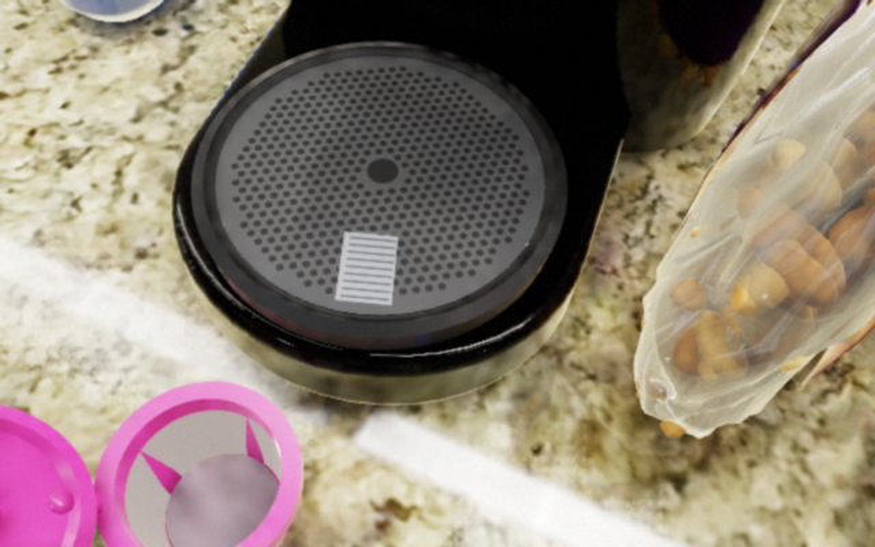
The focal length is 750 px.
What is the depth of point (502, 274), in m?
0.229
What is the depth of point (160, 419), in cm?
19.9
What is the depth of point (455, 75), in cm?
27.1
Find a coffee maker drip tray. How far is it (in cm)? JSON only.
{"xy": [440, 238], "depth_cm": 23.3}
